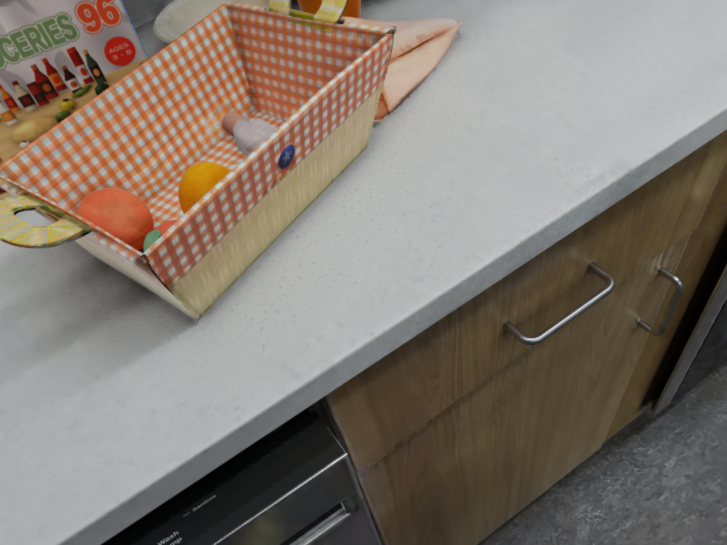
**Question:** dist the surface at 409,483 to the surface at 23,158 (centimeters)? A rough figure will do. Reply in plain English.
**Answer:** Measured in 3D, the distance from the surface at 409,483 to the surface at 23,158 is 49 cm.

**Question:** How much is the distance from the surface at 159,306 to the surface at 144,27 (centimeters)? A rough figure will do. Reply in plain English.
**Answer:** The segment joining the surface at 159,306 and the surface at 144,27 has a length of 49 cm.

**Question:** What's the distance from my viewpoint to the surface at 686,168 (centimeters)? A rough figure will do. Reply in plain English.
**Answer:** From the lens, the surface at 686,168 is about 54 cm away.

**Question:** Work out how far the surface at 688,229 is from the camera's viewpoint. (Unit: centimeters) A rough figure will do. Reply in plain English.
**Answer:** The image puts the surface at 688,229 at a depth of 64 cm.

**Question:** Taking the surface at 492,105 as the reference, how far behind it is the surface at 144,27 in depth (centimeters)? A rough figure will do. Reply in plain English.
**Answer:** Seen from the camera, the surface at 144,27 lies further off than the surface at 492,105 by about 23 cm.

**Question:** From the camera's point of view, is the surface at 409,483 or the surface at 23,158 farther away? Reply in plain English.
**Answer:** Of the surface at 23,158 and the surface at 409,483, the more distant from the viewpoint is the surface at 409,483.

**Question:** Find the distance between the surface at 159,306 and the camera. (Unit: centimeters) A rough figure will do. Reply in plain English.
**Answer:** The surface at 159,306 sits 44 cm from the camera.

